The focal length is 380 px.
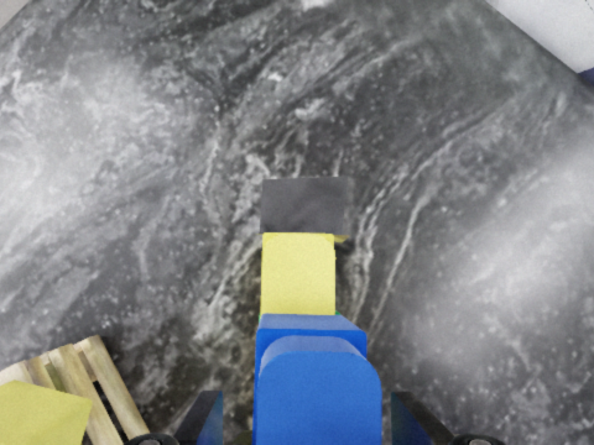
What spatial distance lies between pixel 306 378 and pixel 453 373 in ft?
0.472

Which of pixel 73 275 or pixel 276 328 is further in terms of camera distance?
pixel 73 275

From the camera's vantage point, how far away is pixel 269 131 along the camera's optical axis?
8.30 inches

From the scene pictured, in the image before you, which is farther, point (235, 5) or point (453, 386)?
point (235, 5)

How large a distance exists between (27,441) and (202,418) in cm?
5.3

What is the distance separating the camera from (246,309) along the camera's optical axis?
0.200 metres

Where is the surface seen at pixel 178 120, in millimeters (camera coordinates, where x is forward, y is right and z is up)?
(211, -66, 57)

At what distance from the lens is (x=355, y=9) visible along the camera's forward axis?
0.219 metres

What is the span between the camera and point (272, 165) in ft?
0.685

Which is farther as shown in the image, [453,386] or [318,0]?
[318,0]

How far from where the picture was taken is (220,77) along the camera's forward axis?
0.214m

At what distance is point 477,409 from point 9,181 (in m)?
0.278

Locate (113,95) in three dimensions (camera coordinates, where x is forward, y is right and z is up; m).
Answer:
(0.212, -0.104, 0.071)

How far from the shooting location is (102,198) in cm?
20.6

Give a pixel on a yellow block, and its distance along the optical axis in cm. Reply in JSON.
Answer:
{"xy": [292, 287], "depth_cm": 14.4}

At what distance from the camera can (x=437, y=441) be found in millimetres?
84

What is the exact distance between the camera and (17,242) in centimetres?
20.2

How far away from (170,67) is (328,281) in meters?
0.155
